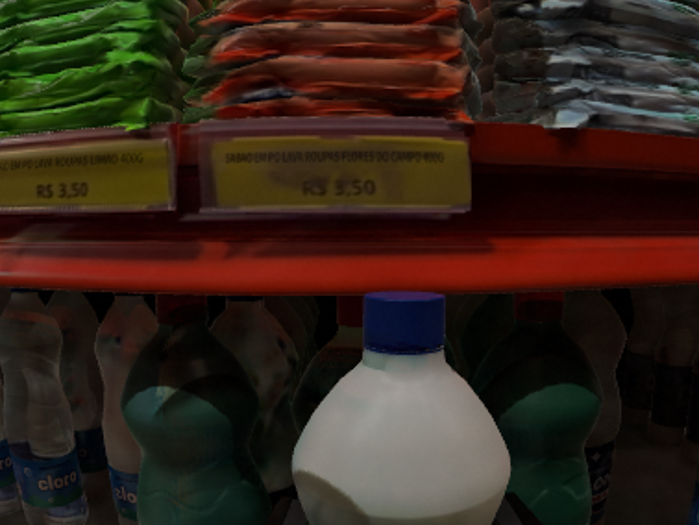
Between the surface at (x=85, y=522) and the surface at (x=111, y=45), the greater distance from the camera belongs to the surface at (x=85, y=522).
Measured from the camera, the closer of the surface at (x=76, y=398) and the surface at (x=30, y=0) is the surface at (x=30, y=0).
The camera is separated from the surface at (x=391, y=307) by 14.8 centimeters.
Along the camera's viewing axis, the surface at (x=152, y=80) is 19.4 centimeters out.
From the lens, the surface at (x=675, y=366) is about 53.3 centimeters away.
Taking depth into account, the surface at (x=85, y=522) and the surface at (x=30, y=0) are 45.6 centimeters apart.
